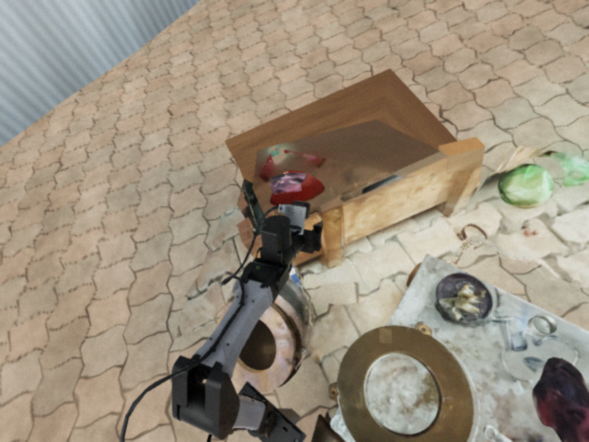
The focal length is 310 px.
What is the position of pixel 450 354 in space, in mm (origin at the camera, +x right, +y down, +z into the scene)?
(400, 343, 806)

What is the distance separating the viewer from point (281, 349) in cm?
109.2

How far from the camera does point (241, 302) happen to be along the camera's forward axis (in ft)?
1.890

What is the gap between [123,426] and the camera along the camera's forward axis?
0.429 m

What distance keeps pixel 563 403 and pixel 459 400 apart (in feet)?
0.706

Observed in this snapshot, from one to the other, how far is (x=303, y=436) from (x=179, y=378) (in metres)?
0.471

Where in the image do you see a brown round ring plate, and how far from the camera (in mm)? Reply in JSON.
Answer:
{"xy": [350, 390], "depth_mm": 813}

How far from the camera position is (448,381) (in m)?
0.778

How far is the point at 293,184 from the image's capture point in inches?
41.53

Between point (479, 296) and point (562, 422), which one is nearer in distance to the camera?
point (562, 422)

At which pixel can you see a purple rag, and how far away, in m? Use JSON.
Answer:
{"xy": [293, 178], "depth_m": 1.074}

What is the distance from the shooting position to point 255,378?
113.9cm

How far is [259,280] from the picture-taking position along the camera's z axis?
25.14 inches

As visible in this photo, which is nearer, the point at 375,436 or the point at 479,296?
the point at 375,436

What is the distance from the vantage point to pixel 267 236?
0.648 metres

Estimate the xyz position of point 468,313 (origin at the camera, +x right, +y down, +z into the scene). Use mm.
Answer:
(468, 248, 844)

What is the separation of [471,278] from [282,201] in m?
0.610

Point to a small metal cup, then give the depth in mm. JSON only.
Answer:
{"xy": [543, 326], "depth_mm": 812}

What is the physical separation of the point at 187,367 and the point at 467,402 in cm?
67.0

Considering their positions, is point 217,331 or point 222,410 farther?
point 217,331
